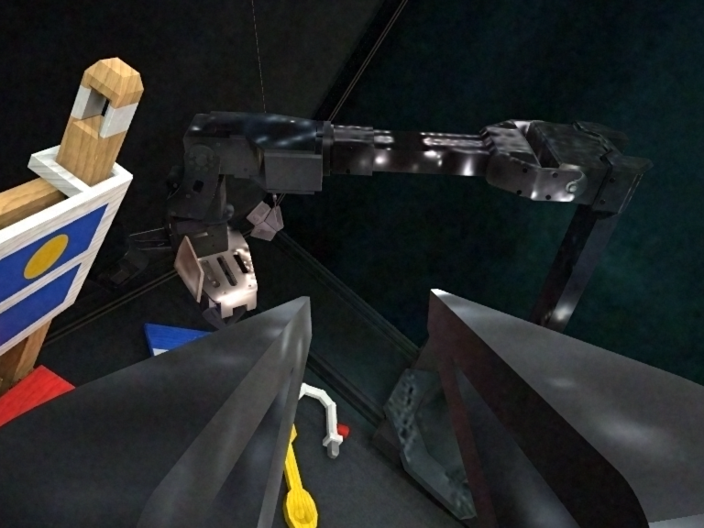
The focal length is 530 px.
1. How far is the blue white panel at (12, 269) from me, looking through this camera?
Approximately 9.0 inches.
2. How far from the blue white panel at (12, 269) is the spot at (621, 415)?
Roughly 9.7 inches.
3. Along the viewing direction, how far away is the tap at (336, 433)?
It's 24.8 inches away.
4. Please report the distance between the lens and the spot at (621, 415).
2.1 inches.
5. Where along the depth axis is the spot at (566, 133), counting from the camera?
It's about 18.5 inches away.
